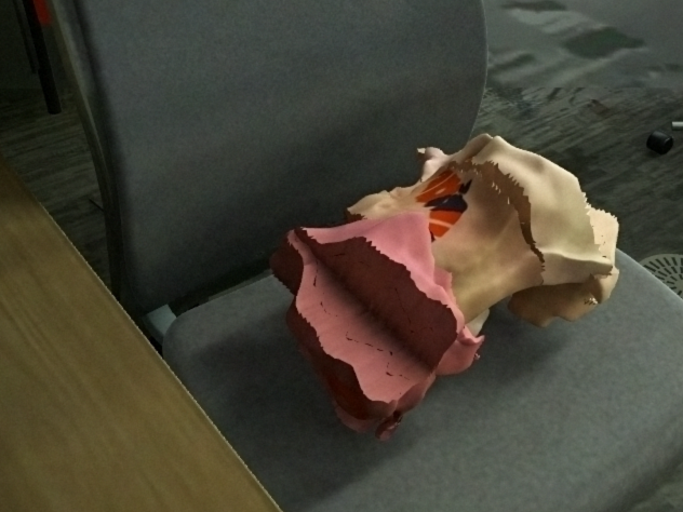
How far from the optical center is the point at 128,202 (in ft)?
2.488

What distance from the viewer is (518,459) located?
2.303 ft

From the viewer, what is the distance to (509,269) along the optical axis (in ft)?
2.327

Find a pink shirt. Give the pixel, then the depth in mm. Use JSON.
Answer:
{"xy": [355, 337], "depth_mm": 654}

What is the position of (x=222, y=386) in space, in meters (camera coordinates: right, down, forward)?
(-0.110, 0.120, 0.746)

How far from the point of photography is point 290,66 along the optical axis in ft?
2.641

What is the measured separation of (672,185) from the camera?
78.79 inches

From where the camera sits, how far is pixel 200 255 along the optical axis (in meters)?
0.893

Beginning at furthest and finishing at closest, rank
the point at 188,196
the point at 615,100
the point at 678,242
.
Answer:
the point at 615,100 → the point at 678,242 → the point at 188,196

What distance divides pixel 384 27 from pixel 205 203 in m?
0.262

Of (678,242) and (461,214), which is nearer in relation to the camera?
(461,214)

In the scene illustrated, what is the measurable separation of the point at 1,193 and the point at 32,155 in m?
1.443

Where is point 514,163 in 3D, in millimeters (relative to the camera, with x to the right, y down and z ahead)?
(155, -82, 725)

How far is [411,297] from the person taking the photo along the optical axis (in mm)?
640

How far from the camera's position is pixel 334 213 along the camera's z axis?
102.5 centimetres

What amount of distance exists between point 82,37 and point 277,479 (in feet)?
1.329

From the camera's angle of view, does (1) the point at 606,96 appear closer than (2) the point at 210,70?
No

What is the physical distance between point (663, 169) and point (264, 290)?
1.522 meters
